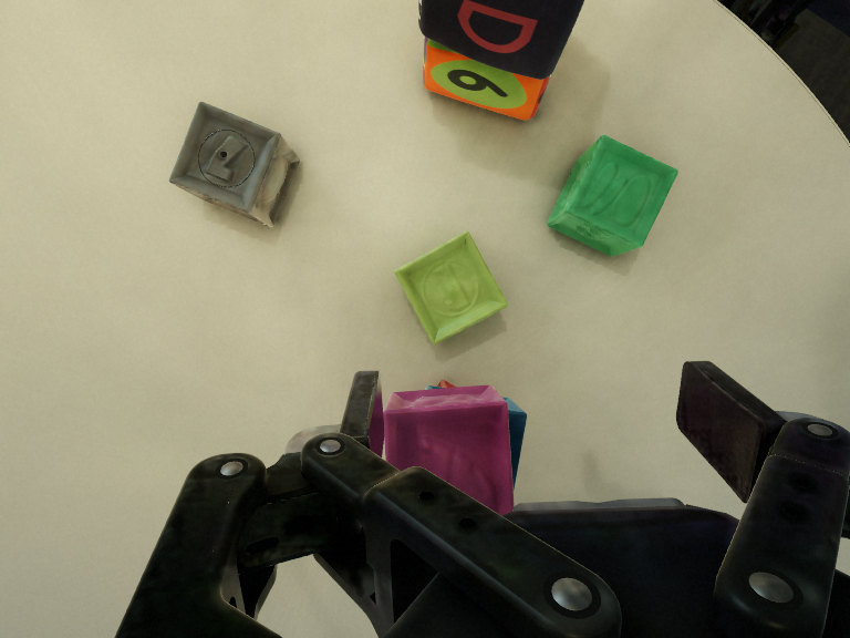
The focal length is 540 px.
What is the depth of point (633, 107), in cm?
39.5
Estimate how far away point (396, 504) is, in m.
0.09
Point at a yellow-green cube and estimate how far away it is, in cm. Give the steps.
Position in the image: (459, 275)
Edge pixels: (430, 250), (471, 325)
Size in pixels = sqrt((471 - 430)^2 + (325 - 250)^2) = 85 px
Real size: about 5.4 cm
Depth = focal length * real size / size in pixels = 540 * 5.4 / 85 = 34.3 cm
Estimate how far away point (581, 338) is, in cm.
39.5
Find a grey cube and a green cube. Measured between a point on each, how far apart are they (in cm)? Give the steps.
Grey cube: at (220, 170), depth: about 34.2 cm
Green cube: at (618, 218), depth: about 34.2 cm
Offset across the image: about 25.4 cm
Depth offset = 34.2 - 34.2 = 0.0 cm
Total distance = sqrt(offset across the image^2 + depth offset^2) = sqrt(25.4^2 + 0.0^2) = 25.4 cm
